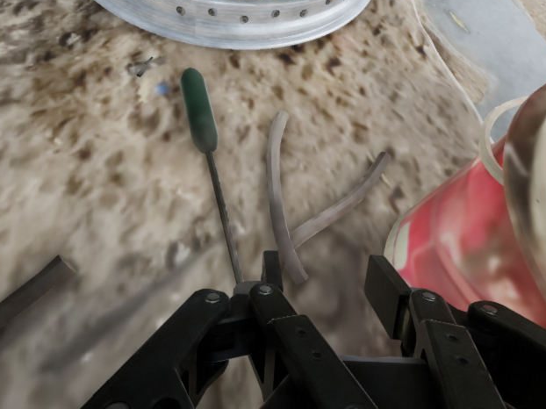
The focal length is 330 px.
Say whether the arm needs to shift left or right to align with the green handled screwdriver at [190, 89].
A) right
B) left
B)
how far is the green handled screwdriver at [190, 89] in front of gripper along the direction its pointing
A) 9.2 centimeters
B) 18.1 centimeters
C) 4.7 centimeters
B)
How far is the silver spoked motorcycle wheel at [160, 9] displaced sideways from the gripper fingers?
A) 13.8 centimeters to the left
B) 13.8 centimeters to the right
A)
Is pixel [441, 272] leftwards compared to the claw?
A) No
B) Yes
A)
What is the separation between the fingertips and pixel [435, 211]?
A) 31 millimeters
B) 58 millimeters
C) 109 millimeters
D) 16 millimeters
C)
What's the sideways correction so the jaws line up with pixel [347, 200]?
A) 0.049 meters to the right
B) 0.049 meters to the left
A)
